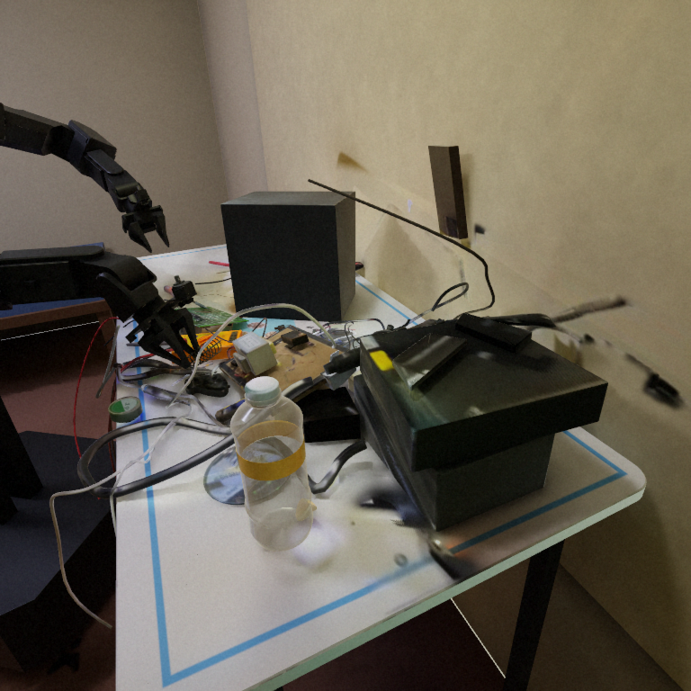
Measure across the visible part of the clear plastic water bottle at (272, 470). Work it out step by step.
Actual size: about 7.0 cm
Endpoints: (241, 475), (306, 466)
Size in pixels = sqrt((306 - 241)^2 + (475 - 466)^2) = 66 px
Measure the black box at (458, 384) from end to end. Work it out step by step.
Actual size: about 24.6 cm
Endpoints: (378, 407), (562, 356)
Size in pixels = sqrt((562 - 378)^2 + (407 - 356)^2) = 191 px
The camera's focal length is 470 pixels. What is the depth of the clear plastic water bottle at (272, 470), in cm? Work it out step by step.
Depth = focal length * actual size / size in pixels = 470 * 7.0 / 66 = 49.8 cm
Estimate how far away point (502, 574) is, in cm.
102.9
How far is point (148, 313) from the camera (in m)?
0.762
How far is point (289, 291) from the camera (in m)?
1.055
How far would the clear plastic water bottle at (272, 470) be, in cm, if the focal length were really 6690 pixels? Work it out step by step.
Depth = focal length * actual size / size in pixels = 6690 * 7.0 / 66 = 709.5 cm
